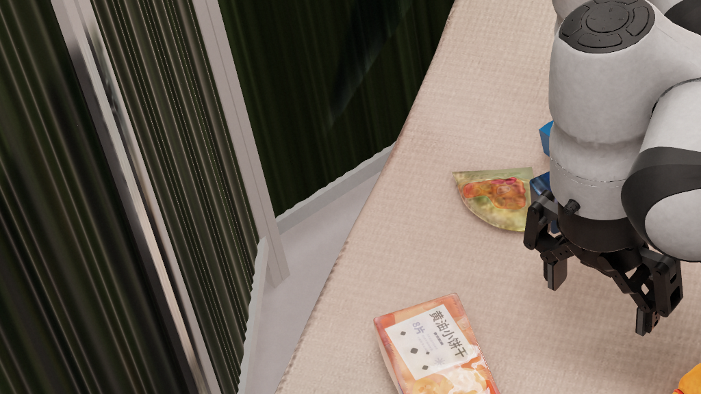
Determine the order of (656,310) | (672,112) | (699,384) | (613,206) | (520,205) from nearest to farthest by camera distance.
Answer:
(672,112), (613,206), (656,310), (699,384), (520,205)

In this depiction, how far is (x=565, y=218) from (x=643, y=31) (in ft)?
0.685

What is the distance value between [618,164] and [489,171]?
2.030ft

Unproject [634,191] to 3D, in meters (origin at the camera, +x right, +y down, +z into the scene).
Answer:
(0.202, -0.004, 1.116)

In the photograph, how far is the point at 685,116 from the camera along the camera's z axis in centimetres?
112.5

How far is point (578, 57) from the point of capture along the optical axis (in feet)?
3.762

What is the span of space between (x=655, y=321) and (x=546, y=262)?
10.8 cm

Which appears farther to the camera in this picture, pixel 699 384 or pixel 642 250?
pixel 699 384

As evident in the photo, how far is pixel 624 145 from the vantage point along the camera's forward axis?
3.920 ft

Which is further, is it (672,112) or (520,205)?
(520,205)

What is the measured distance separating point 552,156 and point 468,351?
0.407 meters

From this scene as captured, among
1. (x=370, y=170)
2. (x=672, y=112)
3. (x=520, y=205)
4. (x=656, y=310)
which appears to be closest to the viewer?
(x=672, y=112)

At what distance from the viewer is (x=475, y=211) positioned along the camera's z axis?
1786 mm

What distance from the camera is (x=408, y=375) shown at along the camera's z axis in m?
1.596

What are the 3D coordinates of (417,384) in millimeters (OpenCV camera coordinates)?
(68, 191, 1586)

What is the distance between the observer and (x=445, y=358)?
1604 mm

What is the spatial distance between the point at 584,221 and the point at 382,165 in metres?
1.476

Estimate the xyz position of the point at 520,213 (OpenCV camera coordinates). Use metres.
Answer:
(0.192, 0.018, 1.766)

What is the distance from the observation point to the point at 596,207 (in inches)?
48.95

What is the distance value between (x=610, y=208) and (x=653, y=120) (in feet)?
0.365

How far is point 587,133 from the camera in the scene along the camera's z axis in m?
1.187

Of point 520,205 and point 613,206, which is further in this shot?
point 520,205
